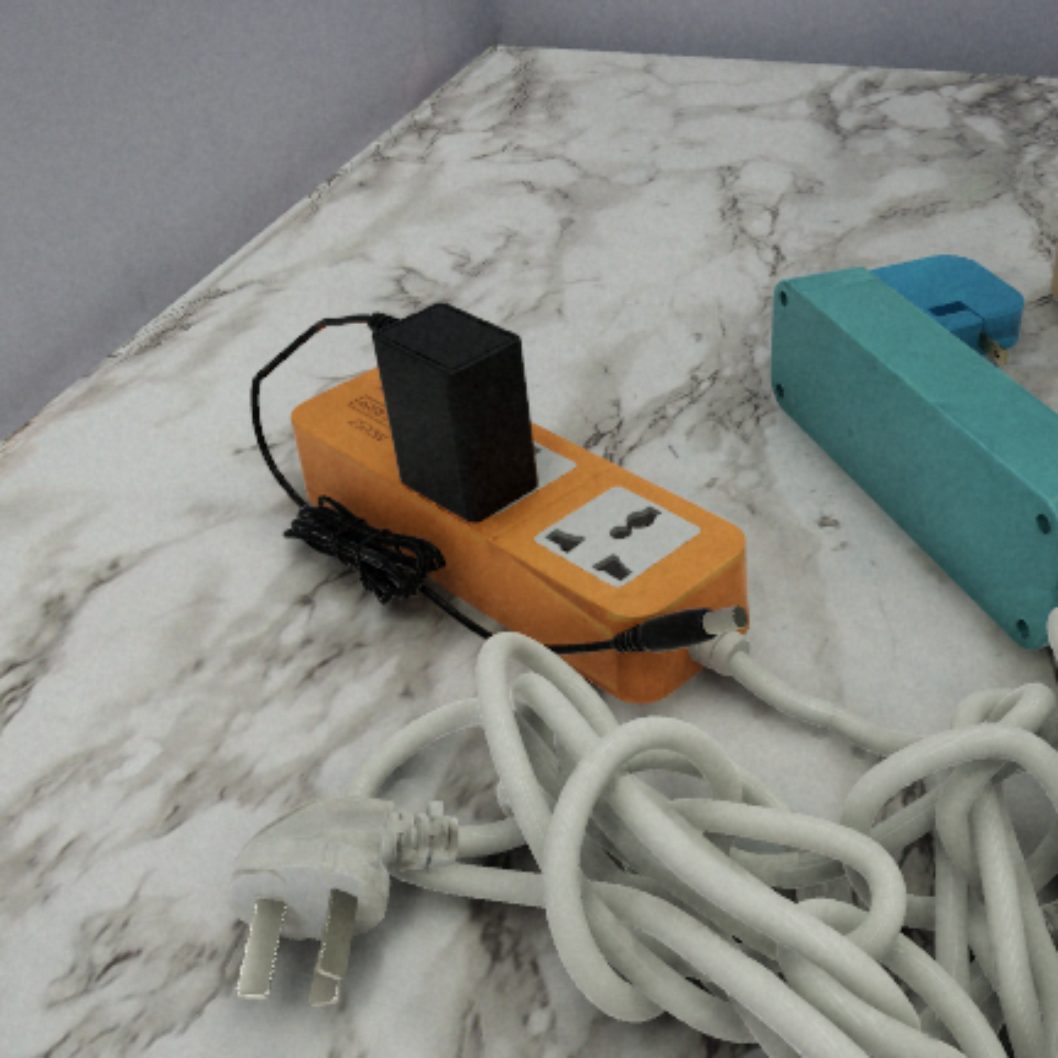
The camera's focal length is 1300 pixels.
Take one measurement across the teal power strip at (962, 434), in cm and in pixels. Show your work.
True size ≈ 5.9 cm
Opposite edges: (886, 511), (1016, 382)
Apparent size = √((1016 − 886)² + (511 − 382)²) = 183 px
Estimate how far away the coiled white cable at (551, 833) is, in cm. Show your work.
True size ≈ 13.2 cm
Opposite edges: (296, 805), (901, 873)
Apparent size = √((901 − 296)² + (873 − 805)²) = 609 px
Distance from the camera = focal length × true size / apparent size = 1300 × 13.2 / 609 = 28.2 cm
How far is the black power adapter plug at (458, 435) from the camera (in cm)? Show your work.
True size ≈ 6.1 cm
Opposite edges: (440, 304), (471, 521)
Apparent size = √((471 − 440)² + (521 − 304)²) = 219 px
Distance from the camera = focal length × true size / apparent size = 1300 × 6.1 / 219 = 36.2 cm
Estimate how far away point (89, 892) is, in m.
0.302
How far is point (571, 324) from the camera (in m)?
0.522
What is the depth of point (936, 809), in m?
0.274
